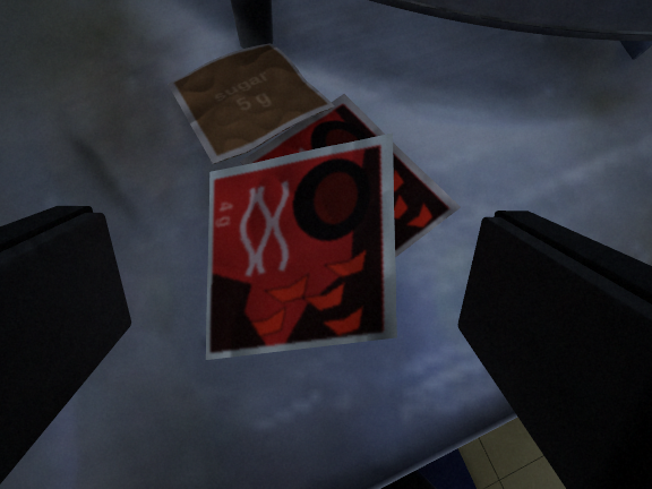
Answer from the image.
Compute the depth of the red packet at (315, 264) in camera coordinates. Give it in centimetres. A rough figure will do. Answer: 10
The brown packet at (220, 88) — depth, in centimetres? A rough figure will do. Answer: 12
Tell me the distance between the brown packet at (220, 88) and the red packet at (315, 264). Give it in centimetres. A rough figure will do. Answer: 7
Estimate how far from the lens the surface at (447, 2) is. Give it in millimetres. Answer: 91
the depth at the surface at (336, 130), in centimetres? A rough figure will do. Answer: 12
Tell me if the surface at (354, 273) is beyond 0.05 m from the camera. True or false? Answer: true
